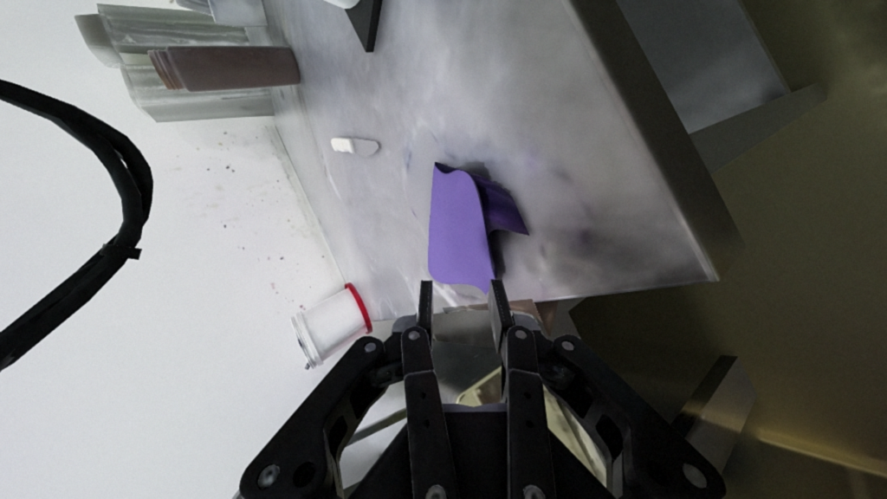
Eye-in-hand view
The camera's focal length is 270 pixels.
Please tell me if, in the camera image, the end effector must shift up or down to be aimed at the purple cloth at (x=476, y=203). up
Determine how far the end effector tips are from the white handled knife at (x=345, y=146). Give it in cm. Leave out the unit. 30.7
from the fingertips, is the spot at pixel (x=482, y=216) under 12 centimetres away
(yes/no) Yes.
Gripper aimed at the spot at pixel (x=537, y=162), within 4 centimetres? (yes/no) No.
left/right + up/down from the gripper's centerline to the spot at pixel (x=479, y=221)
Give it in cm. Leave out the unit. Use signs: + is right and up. 1.4, 2.9
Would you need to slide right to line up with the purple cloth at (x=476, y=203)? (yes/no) Yes.
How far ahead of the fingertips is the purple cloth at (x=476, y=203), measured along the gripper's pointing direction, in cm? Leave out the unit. 3.9
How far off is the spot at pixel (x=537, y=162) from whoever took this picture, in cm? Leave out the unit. 14.4
